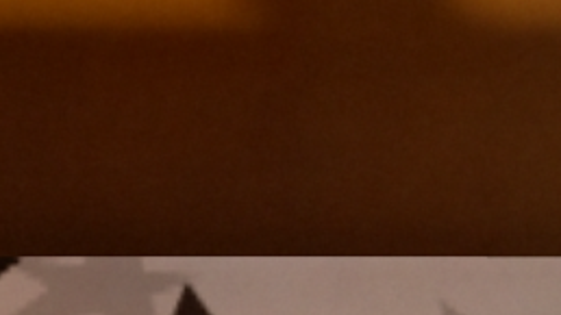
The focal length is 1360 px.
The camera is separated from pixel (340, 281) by 188 mm.
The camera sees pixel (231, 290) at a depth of 185 mm.
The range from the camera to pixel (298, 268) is 190 mm.
